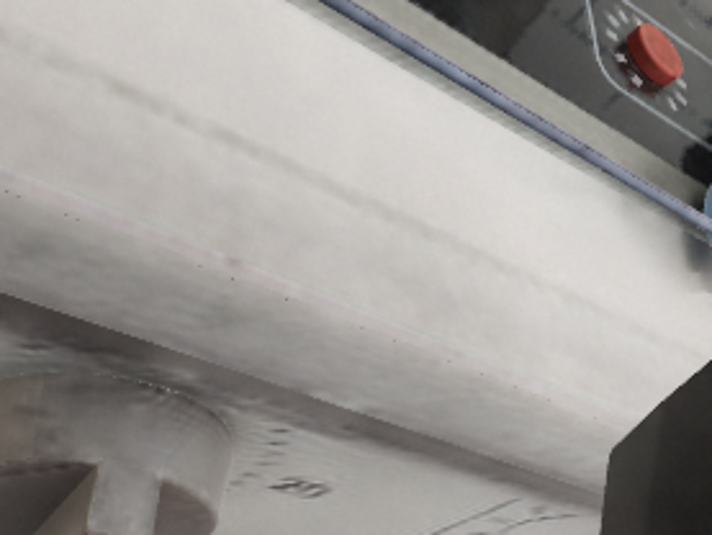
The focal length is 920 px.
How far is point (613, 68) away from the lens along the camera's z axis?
0.167 metres

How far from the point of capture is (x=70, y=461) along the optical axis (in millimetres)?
122

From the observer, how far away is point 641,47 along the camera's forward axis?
171 mm

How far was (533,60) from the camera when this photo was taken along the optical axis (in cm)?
15.0

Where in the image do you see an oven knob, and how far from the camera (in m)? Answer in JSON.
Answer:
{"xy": [62, 495], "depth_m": 0.131}
